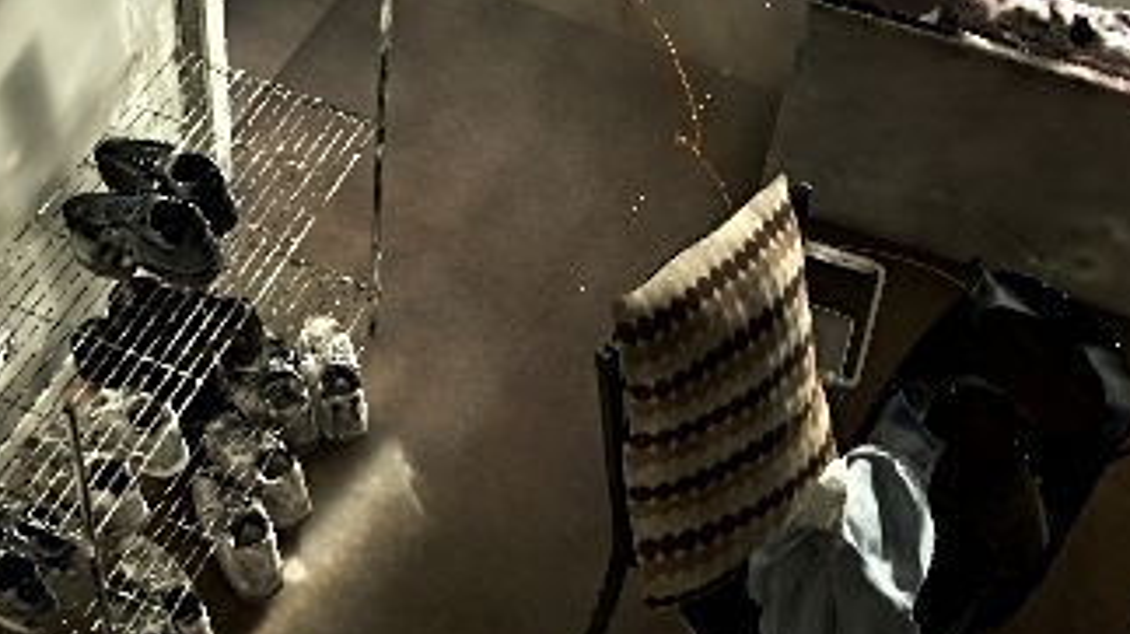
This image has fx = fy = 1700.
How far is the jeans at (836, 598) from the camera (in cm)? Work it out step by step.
Actual span ≈ 23.9 cm
Edge pixels: (745, 589), (913, 606)
Span in the image = √((913 − 745)² + (606 − 589)²) = 169 px
Depth = focal length × actual span ÷ span in the image = 1700 × 23.9 ÷ 169 = 240.4 cm
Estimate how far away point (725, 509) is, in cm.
247.7
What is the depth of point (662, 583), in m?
2.49
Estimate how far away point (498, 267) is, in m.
3.54
